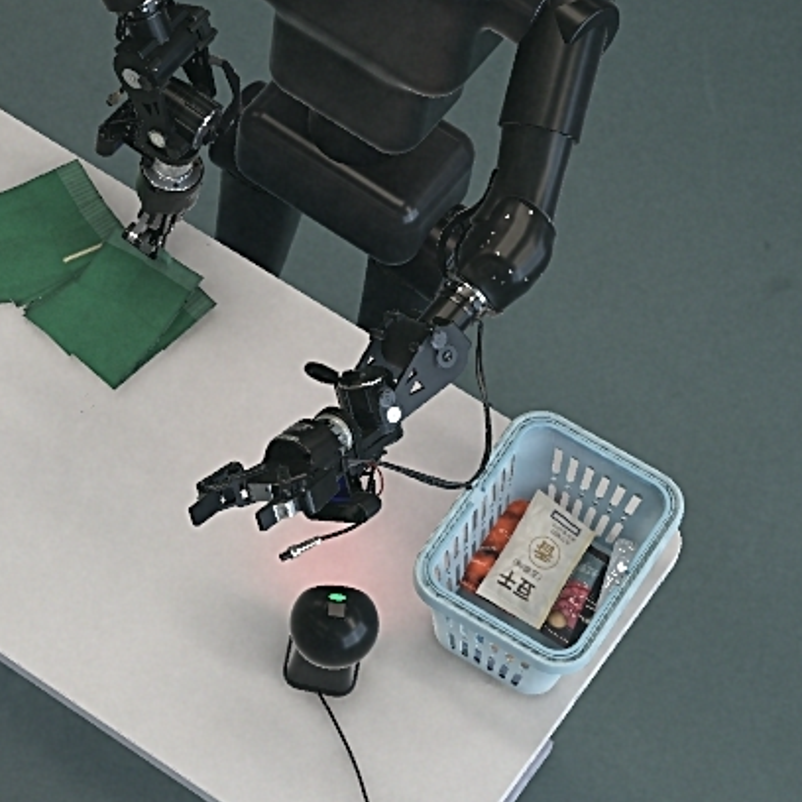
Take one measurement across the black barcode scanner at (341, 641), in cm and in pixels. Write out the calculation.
Physical size ≈ 9.3 cm
Endpoints: (289, 631), (372, 648)
Apparent size = √((372 - 289)² + (648 - 631)²) = 85 px
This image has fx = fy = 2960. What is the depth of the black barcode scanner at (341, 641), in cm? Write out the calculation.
Depth = focal length · physical size / apparent size = 2960 · 9.3 / 85 = 323.9 cm
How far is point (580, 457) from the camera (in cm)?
333.6
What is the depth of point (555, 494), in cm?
340.9
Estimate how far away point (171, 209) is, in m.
3.446
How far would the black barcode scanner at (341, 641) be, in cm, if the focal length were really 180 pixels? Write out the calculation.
Depth = focal length · physical size / apparent size = 180 · 9.3 / 85 = 19.7 cm
